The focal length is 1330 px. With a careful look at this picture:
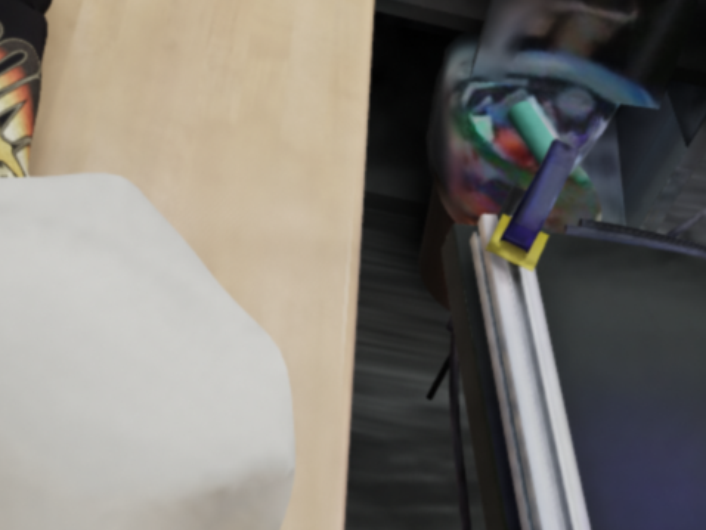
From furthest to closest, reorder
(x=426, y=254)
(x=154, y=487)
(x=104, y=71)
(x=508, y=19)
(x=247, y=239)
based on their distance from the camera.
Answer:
(x=426, y=254), (x=508, y=19), (x=104, y=71), (x=247, y=239), (x=154, y=487)

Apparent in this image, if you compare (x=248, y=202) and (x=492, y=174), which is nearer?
(x=248, y=202)

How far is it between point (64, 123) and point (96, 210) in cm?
26.7

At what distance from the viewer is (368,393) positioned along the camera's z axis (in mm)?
1938

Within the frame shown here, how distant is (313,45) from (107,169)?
0.176m

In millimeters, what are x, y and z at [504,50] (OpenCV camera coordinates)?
(208, -294, 1807)

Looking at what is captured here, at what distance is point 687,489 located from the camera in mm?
691

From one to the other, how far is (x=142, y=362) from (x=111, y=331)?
0.052 feet

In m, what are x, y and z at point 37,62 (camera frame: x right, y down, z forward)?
(-0.170, -0.109, 0.718)

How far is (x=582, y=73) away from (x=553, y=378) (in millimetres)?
1224

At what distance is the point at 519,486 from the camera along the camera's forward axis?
64.4cm

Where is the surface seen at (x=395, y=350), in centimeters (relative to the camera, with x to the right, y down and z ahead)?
(6.3, 12.9, 199.8)

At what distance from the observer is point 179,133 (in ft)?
2.541

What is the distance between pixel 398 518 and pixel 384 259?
0.457m

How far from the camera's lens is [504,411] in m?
0.671

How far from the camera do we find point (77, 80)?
78.2 cm

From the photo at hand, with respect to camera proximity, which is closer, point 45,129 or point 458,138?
point 45,129

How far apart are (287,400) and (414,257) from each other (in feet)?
5.330

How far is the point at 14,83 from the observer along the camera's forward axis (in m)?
0.692

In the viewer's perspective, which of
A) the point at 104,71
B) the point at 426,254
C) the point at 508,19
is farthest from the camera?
the point at 426,254

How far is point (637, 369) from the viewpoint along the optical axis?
0.733m

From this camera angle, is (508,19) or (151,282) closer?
(151,282)

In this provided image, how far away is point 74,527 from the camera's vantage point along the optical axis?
1.494 ft
